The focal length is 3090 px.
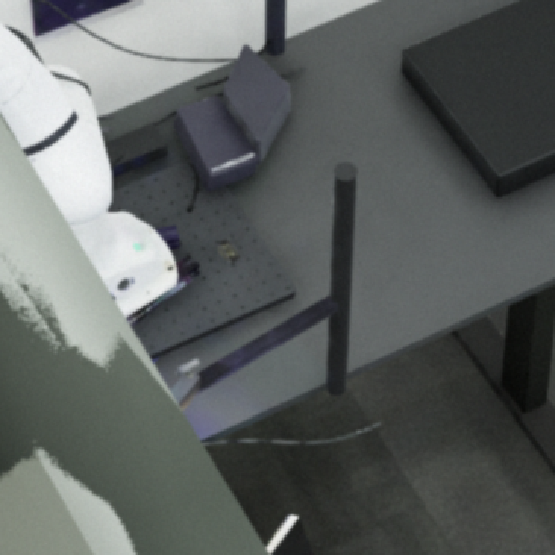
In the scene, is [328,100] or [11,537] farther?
[328,100]

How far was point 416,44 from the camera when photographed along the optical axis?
4.881 metres

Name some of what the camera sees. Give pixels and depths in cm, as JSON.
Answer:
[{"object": "flat black box", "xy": [499, 68], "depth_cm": 484.9}]

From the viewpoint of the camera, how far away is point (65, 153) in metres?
4.221

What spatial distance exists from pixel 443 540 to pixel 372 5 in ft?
3.417

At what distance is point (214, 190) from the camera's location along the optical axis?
4.755 meters

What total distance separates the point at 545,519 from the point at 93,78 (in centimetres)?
118.5

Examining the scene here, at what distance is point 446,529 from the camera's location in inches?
216.89

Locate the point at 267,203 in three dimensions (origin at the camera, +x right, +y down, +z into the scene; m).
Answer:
(-0.015, -0.114, 4.763)

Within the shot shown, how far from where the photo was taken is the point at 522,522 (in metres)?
5.519

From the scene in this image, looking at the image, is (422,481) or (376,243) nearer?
(376,243)

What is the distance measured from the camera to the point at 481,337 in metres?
5.631

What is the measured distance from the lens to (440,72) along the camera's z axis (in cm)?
484.6

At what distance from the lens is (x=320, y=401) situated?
567.6 centimetres

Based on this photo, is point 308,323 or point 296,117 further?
point 296,117

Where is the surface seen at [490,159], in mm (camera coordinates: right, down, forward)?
(327, -181, 4738)

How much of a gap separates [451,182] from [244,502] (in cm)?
99.3

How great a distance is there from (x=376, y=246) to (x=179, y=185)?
321 millimetres
